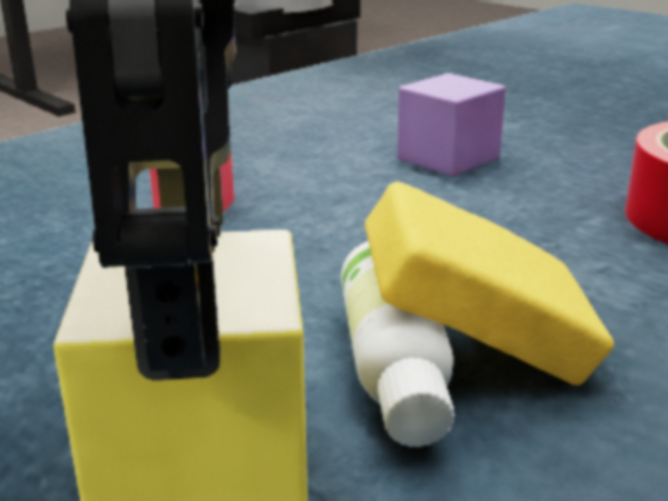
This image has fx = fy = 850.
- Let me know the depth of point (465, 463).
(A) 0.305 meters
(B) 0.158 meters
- (A)
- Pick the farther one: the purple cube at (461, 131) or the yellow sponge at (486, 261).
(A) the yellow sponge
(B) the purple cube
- (B)
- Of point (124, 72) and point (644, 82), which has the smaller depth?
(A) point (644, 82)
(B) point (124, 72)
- (B)
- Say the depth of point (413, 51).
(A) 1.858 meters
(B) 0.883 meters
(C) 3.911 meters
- (B)
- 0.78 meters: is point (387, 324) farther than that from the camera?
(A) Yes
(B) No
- (B)
